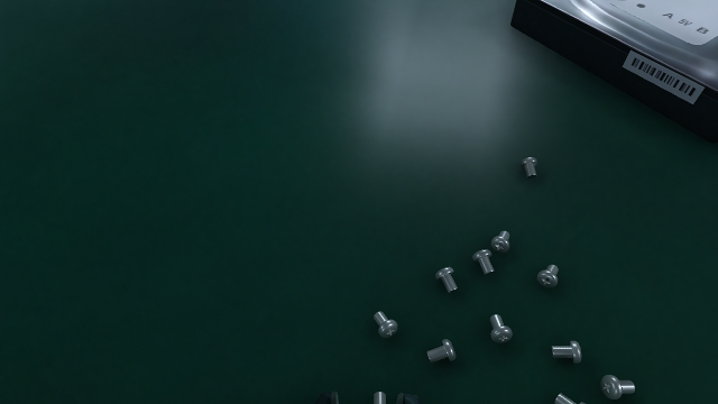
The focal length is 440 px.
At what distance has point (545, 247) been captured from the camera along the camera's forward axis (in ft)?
0.440

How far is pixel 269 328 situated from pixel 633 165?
0.132 m

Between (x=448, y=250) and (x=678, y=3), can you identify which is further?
(x=678, y=3)

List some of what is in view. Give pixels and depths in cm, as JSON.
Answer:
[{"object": "small silver screw", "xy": [502, 331], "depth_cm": 11.2}, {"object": "loose screw", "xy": [444, 348], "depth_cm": 11.2}]

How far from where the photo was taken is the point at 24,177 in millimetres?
162

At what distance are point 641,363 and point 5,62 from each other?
0.921 ft

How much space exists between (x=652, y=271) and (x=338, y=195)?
97 millimetres

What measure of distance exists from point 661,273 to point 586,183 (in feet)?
0.118

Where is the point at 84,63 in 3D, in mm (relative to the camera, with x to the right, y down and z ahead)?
(-129, -65, 208)

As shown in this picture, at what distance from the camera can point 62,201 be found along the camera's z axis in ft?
0.506

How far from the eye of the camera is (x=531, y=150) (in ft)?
0.525

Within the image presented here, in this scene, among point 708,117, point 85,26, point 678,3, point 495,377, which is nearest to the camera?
point 495,377

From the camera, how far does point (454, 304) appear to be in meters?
0.124

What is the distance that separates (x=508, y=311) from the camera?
0.400 ft

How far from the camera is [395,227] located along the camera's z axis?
0.141 m

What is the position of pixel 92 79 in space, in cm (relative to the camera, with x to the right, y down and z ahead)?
(-12.0, -5.5, 20.0)

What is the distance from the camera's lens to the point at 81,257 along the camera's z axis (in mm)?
139

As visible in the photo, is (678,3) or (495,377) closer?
(495,377)
